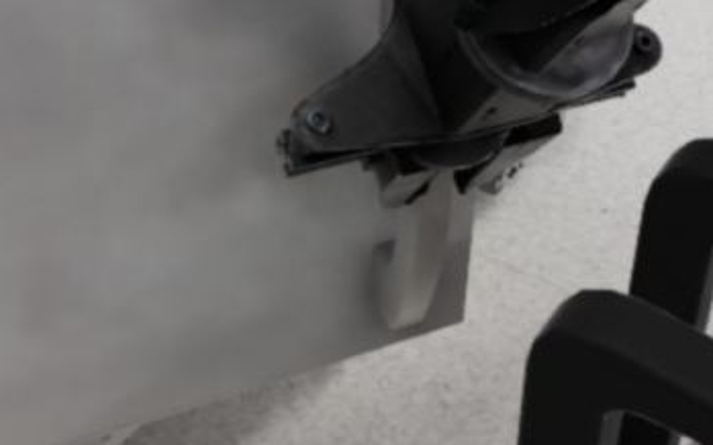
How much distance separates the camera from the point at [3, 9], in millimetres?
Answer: 303 mm
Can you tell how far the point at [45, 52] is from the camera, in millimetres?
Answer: 315 mm
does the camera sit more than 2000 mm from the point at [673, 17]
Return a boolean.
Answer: false
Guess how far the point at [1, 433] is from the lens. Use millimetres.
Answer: 393 mm
